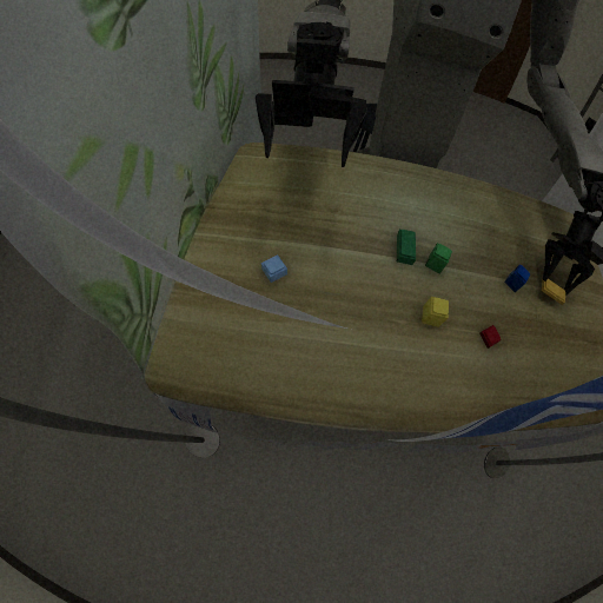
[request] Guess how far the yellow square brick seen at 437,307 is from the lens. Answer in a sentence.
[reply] The yellow square brick seen at 437,307 is at a depth of 44.8 centimetres.
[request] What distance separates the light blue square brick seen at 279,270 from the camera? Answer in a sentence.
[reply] The camera is separated from the light blue square brick seen at 279,270 by 49.5 centimetres.
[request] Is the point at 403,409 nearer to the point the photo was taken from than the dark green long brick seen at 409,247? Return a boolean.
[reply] true
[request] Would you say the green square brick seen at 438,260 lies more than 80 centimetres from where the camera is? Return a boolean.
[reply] false
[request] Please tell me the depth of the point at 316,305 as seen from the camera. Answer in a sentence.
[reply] The distance between the lens and the point at 316,305 is 49.2 centimetres.
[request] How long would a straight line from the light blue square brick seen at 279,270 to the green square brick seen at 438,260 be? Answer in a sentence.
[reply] The 3D distance between the light blue square brick seen at 279,270 and the green square brick seen at 438,260 comes to 27.6 centimetres.
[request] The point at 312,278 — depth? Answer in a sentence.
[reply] The scene depth at the point at 312,278 is 51.3 centimetres.
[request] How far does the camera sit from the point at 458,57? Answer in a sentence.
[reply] The point at 458,57 has a depth from the camera of 42.9 centimetres.
